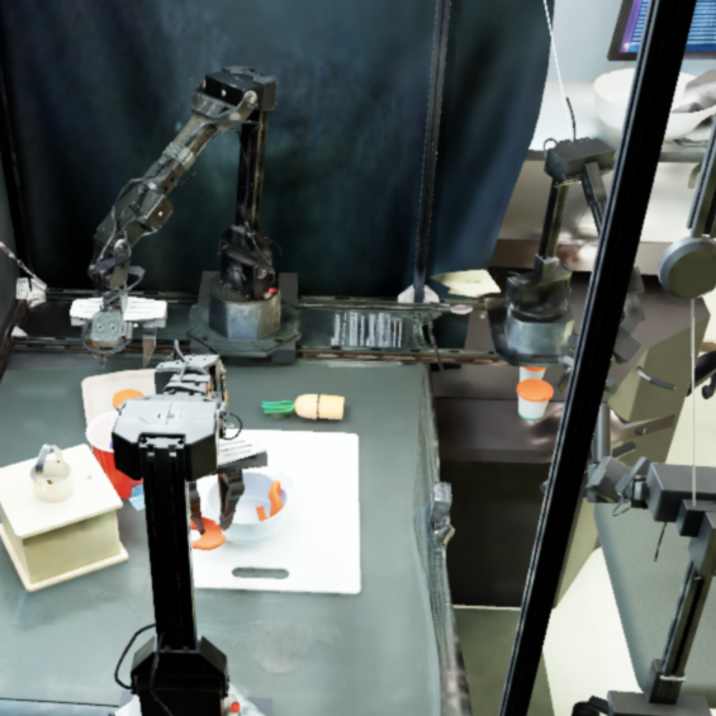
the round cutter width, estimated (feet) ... 0.2
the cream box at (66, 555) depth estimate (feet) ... 5.0
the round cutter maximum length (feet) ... 0.3
